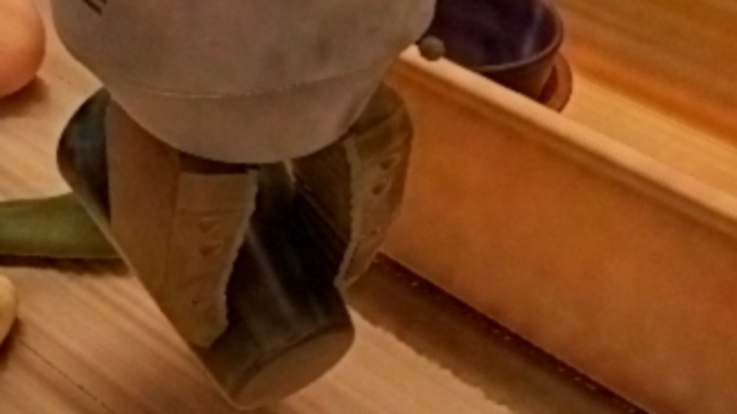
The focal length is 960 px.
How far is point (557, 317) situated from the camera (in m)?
0.417

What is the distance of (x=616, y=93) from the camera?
0.636 m

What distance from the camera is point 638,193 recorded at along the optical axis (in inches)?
13.70

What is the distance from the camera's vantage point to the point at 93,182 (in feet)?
1.075

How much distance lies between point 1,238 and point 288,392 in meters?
0.191

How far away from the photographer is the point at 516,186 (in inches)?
15.35

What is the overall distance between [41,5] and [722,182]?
459 millimetres

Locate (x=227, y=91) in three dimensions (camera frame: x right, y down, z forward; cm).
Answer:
(-3.1, -2.5, 21.4)

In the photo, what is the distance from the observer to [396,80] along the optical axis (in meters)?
0.405

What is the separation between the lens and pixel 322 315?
0.306 metres

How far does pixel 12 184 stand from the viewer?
51.1 centimetres

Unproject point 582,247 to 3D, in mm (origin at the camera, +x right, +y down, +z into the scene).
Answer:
(86, 16, 383)

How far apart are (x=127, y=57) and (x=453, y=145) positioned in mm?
209

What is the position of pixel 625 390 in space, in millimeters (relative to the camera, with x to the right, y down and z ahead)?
(112, 80, 412)

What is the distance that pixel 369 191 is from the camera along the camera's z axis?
288 millimetres
